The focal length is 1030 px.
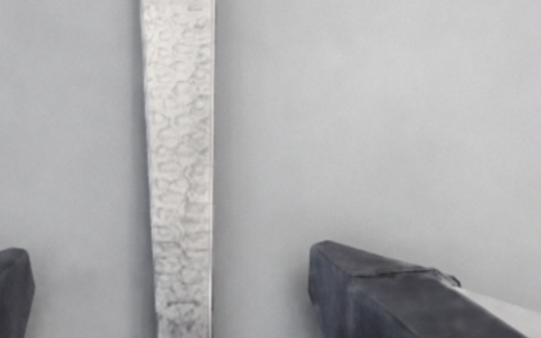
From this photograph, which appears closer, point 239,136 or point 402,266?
point 402,266

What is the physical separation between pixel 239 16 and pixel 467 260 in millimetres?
56

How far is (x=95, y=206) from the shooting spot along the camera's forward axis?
0.171m

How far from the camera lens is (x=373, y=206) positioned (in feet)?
0.568

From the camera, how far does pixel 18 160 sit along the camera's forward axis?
0.563 feet

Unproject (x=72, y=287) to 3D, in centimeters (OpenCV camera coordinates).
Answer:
(-3.2, 1.9, 16.7)

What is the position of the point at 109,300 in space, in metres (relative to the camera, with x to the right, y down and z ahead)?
(-0.026, 0.021, 0.167)

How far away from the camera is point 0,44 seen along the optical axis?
17.6cm

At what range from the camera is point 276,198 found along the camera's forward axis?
6.79 inches

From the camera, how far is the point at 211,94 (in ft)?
0.553

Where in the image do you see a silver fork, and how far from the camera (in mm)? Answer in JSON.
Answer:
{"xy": [183, 230], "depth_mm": 160}

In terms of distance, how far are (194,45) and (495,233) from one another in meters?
0.058

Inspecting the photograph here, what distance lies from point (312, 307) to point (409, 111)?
0.037 meters

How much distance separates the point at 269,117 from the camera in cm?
17.6

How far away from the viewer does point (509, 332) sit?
4.43 inches

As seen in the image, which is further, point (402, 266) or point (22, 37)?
point (22, 37)

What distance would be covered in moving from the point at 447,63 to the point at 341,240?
36 mm
